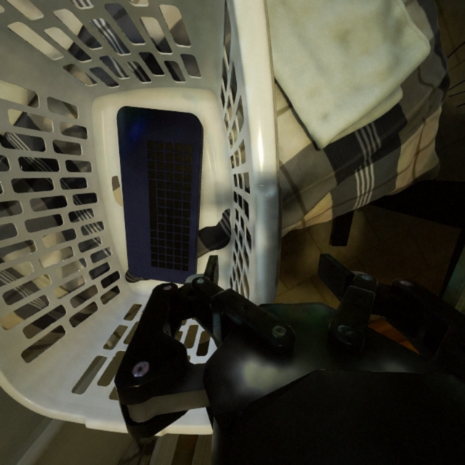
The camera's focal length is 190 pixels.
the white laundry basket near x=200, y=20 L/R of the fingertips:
left
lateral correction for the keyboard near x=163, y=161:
left
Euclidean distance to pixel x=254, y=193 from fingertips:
6 cm
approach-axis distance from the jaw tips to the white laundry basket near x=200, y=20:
12 cm
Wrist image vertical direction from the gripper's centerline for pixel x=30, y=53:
up
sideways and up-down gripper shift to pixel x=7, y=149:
left by 37 cm, up by 11 cm
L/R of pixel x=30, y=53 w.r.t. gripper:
left
